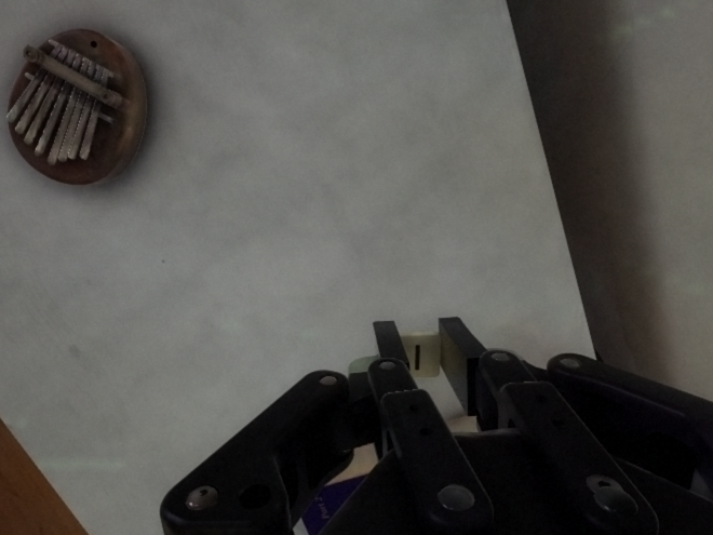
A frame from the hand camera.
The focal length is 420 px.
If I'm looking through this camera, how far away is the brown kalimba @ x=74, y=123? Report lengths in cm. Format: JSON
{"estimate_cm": 18.9}
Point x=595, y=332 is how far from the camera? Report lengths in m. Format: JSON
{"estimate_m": 0.366}
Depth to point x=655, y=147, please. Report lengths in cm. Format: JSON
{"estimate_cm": 23.3}
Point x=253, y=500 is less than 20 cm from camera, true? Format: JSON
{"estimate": true}
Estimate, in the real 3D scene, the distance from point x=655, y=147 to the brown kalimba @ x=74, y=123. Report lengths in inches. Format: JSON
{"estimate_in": 11.6}
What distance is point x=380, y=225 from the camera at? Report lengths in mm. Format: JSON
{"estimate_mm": 233}
